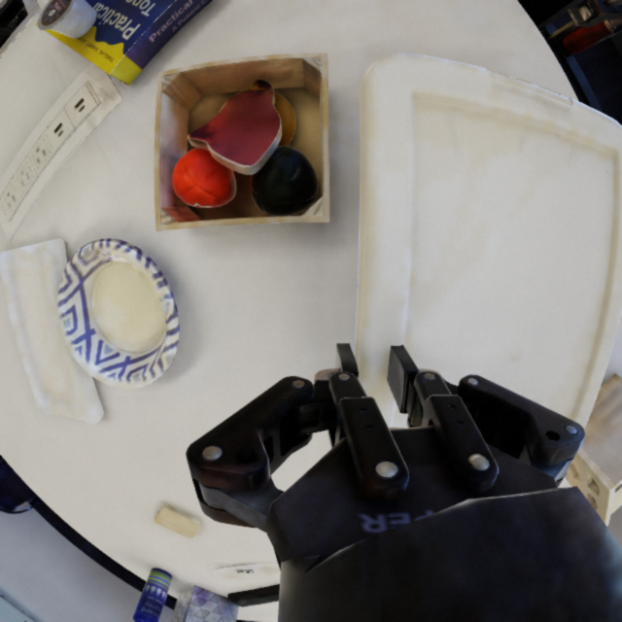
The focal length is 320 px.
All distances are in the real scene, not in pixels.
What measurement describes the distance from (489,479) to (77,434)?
19.89 inches

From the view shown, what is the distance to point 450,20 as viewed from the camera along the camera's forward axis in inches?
8.29

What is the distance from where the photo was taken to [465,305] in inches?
6.41

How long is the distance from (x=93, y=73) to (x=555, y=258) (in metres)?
0.452

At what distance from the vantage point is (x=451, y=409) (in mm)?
94

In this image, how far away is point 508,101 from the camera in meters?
0.124

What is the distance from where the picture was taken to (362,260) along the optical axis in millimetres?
161

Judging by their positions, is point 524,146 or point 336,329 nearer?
point 524,146

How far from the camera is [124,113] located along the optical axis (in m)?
0.242

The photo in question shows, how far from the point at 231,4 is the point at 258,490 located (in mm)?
387

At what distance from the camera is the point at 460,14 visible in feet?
0.677

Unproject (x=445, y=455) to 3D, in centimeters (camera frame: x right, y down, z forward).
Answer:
(3.9, 4.2, 8.1)

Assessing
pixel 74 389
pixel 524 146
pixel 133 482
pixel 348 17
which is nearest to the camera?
pixel 524 146

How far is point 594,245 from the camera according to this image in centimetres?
14.8

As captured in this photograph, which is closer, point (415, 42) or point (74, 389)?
point (415, 42)

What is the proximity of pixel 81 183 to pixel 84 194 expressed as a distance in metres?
0.014

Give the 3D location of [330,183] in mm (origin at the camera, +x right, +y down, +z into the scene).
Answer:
(18, -113, 267)
